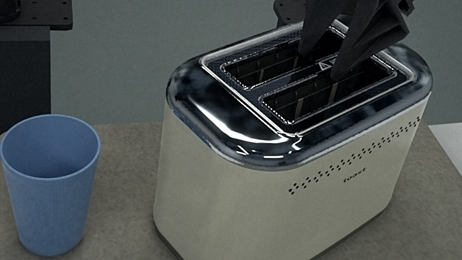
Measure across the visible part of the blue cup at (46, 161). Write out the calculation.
Actual size ≈ 12.3 cm
Opposite edges: (29, 250), (56, 114)
Apparent size = √((56 − 29)² + (250 − 114)²) = 139 px
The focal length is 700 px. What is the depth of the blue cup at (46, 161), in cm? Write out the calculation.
Depth = focal length × actual size ÷ apparent size = 700 × 12.3 ÷ 139 = 61.9 cm
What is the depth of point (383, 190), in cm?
69.7
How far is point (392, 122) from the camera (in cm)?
61.7
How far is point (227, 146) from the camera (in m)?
0.53
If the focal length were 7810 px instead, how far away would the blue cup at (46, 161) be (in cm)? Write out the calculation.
Depth = focal length × actual size ÷ apparent size = 7810 × 12.3 ÷ 139 = 691.1 cm
